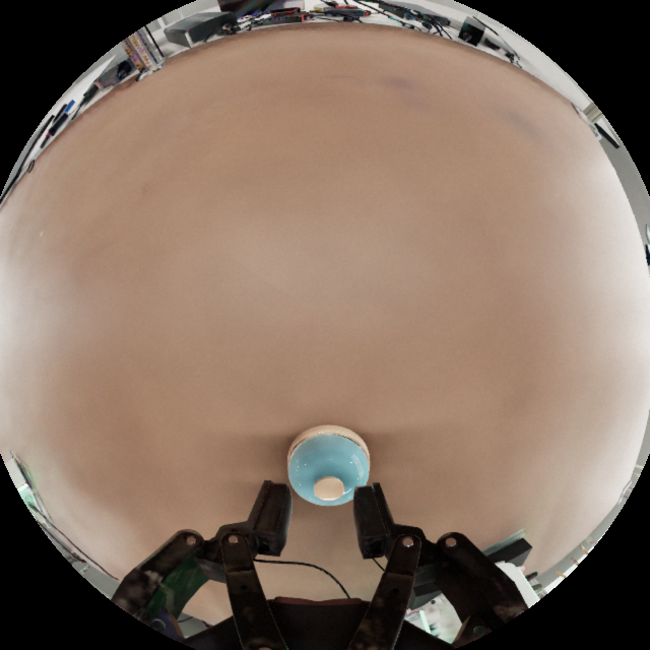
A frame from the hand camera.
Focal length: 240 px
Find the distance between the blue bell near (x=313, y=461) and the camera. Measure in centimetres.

about 14.1cm

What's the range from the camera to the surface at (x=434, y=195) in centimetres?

about 18.3cm

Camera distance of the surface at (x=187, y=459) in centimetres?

about 17.3cm

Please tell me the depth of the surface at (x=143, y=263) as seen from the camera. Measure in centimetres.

about 18.3cm

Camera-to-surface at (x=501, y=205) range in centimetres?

about 18.2cm

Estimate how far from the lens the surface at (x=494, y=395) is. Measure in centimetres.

about 17.3cm

